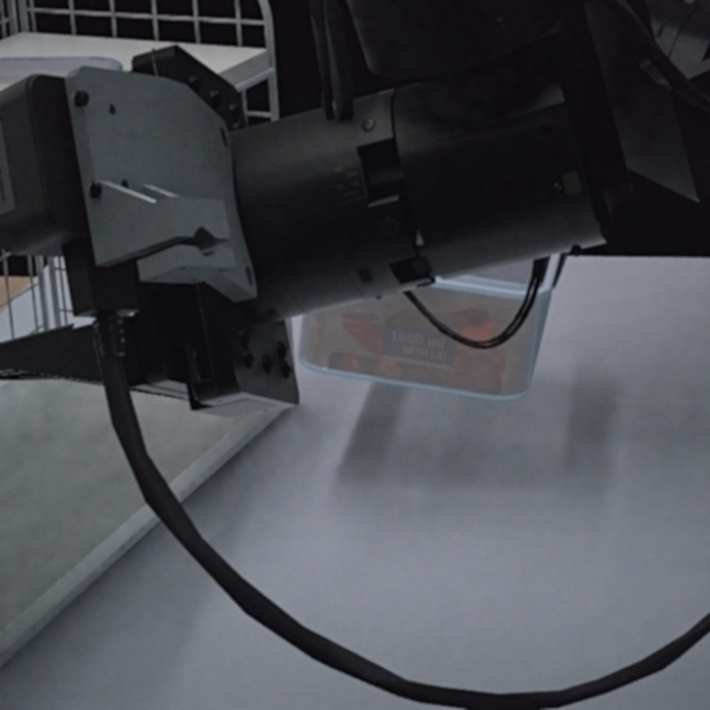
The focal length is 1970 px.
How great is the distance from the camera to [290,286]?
0.555 metres

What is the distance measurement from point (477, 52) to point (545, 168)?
3.8 cm

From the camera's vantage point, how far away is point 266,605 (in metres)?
0.497

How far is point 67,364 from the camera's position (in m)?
0.560

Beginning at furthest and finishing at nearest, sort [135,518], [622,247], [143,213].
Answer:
[622,247] → [135,518] → [143,213]

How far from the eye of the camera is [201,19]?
1.037 meters

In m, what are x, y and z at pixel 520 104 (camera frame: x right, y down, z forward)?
(0.045, -0.068, 0.533)

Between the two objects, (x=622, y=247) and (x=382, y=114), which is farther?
(x=622, y=247)

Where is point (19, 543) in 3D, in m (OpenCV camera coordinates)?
(-0.155, 0.087, 0.908)

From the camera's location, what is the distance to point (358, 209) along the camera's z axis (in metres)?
0.542

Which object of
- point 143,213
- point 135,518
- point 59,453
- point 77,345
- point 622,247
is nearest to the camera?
point 143,213

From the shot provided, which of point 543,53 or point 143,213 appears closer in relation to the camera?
point 143,213

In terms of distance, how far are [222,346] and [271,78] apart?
0.509m

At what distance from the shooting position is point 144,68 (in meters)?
0.556

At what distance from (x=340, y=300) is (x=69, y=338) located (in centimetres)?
7.8

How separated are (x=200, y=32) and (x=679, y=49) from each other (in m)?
1.530

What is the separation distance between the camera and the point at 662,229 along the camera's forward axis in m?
2.027

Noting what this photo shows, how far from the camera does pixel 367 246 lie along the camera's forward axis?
21.47 inches

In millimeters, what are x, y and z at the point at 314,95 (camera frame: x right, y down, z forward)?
(-42, -269, 2043)

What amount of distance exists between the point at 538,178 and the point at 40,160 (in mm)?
135

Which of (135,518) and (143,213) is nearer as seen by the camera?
(143,213)

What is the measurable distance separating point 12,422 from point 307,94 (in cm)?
105.2

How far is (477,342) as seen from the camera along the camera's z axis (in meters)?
0.595
